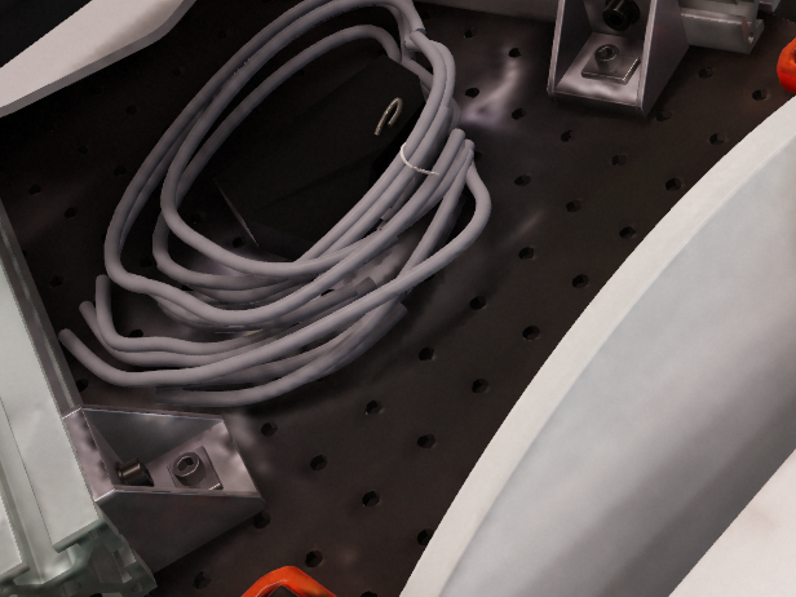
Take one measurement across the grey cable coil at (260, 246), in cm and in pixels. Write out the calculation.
Real size ≈ 16.4 cm
Endpoints: (130, 387), (446, 48)
Size in pixels = √((446 − 130)² + (387 − 48)²) = 463 px
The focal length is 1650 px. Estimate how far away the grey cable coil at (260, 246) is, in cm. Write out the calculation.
Depth = focal length × real size ÷ size in pixels = 1650 × 16.4 ÷ 463 = 58.4 cm
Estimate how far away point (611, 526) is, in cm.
35.6
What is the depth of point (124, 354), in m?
0.557
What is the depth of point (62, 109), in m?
0.674
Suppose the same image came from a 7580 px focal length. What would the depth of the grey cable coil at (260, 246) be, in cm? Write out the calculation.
Depth = focal length × real size ÷ size in pixels = 7580 × 16.4 ÷ 463 = 268.5 cm
